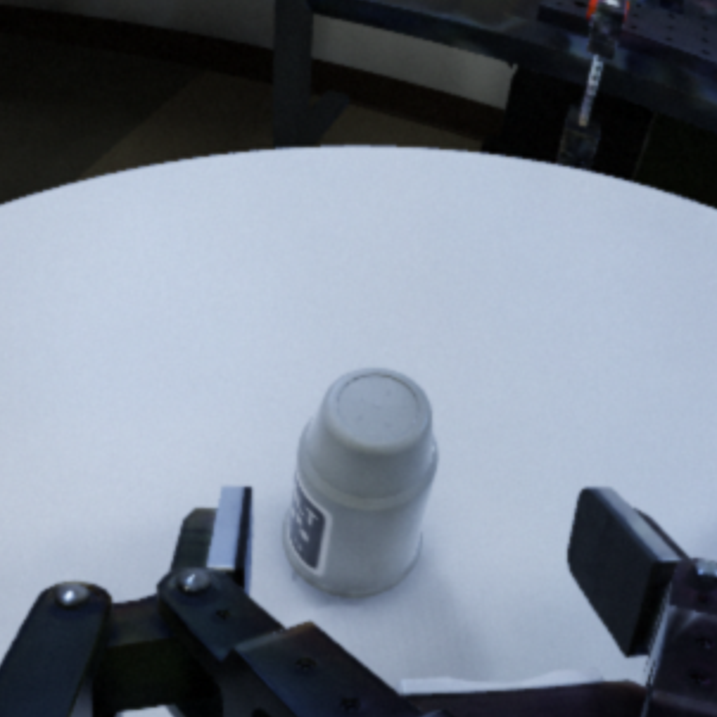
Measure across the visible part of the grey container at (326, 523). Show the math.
True size: about 3.7 cm
Edge pixels: (294, 470), (429, 495)
Apparent size = sqrt((429 - 294)^2 + (495 - 470)^2) = 137 px
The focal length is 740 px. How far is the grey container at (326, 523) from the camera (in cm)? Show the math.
Distance from the camera = focal length * true size / apparent size = 740 * 3.7 / 137 = 20.0 cm
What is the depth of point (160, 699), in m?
0.107
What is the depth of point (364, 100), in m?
1.799
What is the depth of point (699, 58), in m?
0.380
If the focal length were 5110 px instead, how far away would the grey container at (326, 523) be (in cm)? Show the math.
Distance from the camera = focal length * true size / apparent size = 5110 * 3.7 / 137 = 138.0 cm
